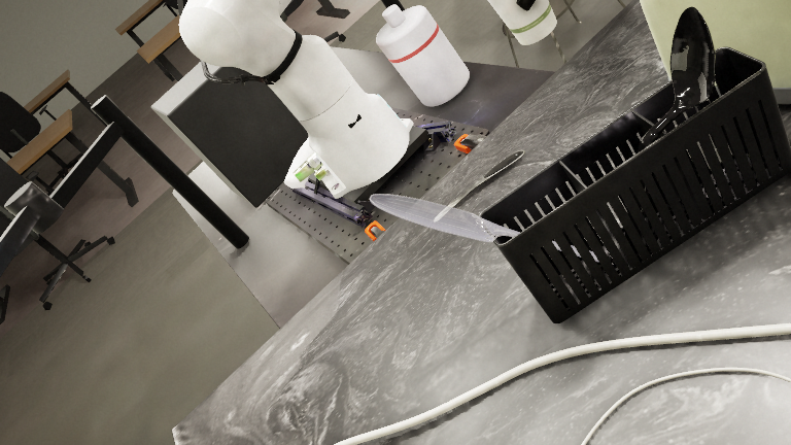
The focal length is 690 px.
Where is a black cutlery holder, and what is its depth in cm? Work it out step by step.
Position in the image: (754, 96)
Endpoints: (516, 272), (775, 95)
Span in the image = √((775 − 516)² + (272 − 95)²) = 314 px
Actual span ≈ 24.8 cm
Distance from the camera = focal length × actual span ÷ span in the image = 690 × 24.8 ÷ 314 = 54.5 cm
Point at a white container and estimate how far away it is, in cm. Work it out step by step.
Position in the image: (417, 44)
Endpoints: (388, 8), (454, 96)
Span in the image = √((454 − 388)² + (96 − 8)²) = 110 px
Actual span ≈ 19.6 cm
Distance from the camera = focal length × actual span ÷ span in the image = 690 × 19.6 ÷ 110 = 122.9 cm
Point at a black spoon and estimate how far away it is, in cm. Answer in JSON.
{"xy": [689, 59], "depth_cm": 54.1}
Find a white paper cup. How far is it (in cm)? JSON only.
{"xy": [535, 29], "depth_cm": 100.6}
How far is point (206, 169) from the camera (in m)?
1.832
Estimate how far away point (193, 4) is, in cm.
90.7
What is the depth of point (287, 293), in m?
1.125
